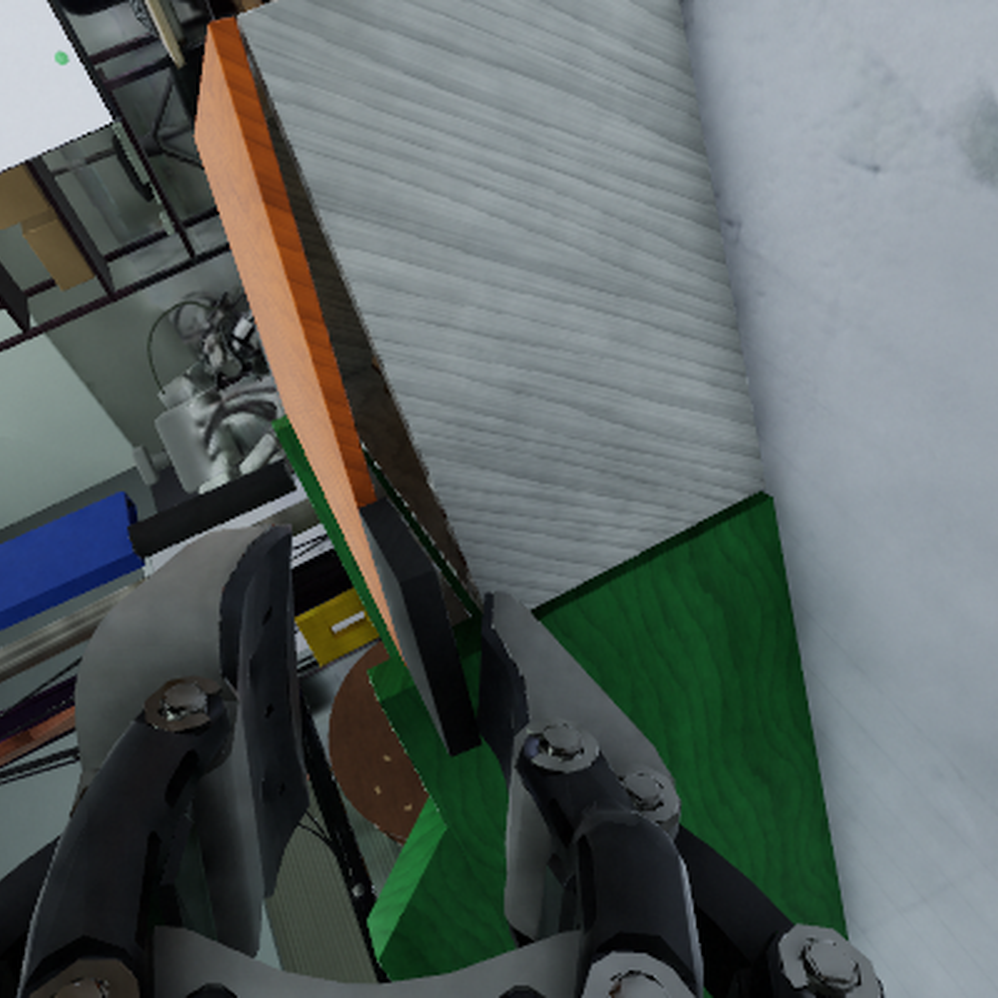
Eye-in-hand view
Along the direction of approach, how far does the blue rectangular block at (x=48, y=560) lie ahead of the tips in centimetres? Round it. The blue rectangular block: 23 centimetres.
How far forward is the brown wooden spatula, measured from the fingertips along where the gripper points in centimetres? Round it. 19 centimetres forward.
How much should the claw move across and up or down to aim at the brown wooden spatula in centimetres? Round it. Translate 24 centimetres to the left and 25 centimetres down.
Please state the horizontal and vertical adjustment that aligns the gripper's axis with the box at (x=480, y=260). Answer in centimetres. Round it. To line the gripper up with the box at (x=480, y=260) in its own frame, it should move 1 centimetre to the right and 6 centimetres up.
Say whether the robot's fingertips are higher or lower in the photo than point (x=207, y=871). The robot's fingertips are higher in the photo.
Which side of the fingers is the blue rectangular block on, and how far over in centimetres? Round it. It's 20 centimetres to the left.
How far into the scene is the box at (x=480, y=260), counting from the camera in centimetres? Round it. Estimated at 13 centimetres.
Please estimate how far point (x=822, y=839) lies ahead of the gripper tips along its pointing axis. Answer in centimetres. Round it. About 3 centimetres, forward only.
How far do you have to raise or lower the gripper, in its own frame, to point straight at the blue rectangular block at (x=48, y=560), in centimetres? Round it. The gripper's vertical error to the blue rectangular block at (x=48, y=560), expressed in its own frame, is 14 centimetres down.
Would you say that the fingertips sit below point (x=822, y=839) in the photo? No.
